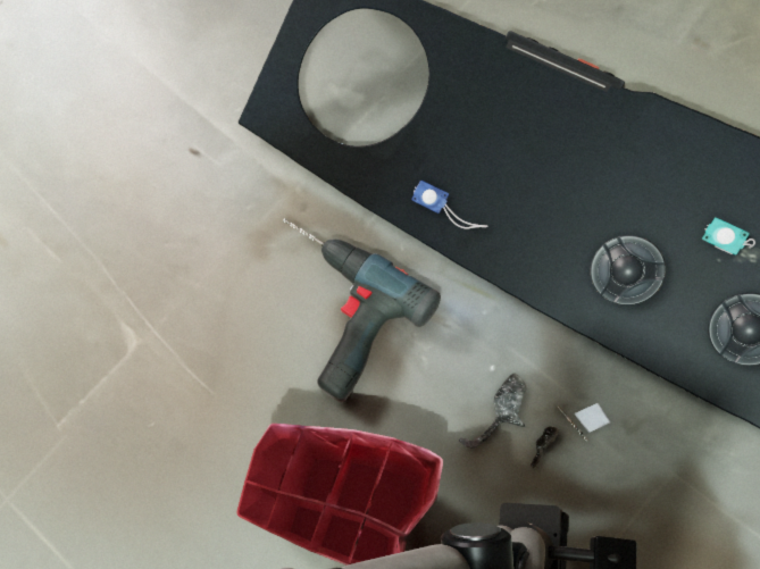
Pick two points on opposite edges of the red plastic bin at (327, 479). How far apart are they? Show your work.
Actual size ~ 20.4 cm
Edge pixels: (248, 467), (422, 516)
Apparent size = sqrt((422 - 248)**2 + (516 - 467)**2) = 181 px
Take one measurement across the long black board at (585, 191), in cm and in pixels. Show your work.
Actual size ~ 28.8 cm
Edge pixels: (527, 305), (637, 90)
Apparent size = sqrt((637 - 527)**2 + (305 - 90)**2) = 242 px
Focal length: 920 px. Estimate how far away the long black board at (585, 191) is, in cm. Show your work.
Depth = focal length * actual size / apparent size = 920 * 28.8 / 242 = 109.5 cm
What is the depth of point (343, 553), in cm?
113.1
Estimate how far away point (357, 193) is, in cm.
124.7
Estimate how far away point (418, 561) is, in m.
0.796
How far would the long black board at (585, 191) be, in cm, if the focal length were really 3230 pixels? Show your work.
Depth = focal length * actual size / apparent size = 3230 * 28.8 / 242 = 384.4 cm
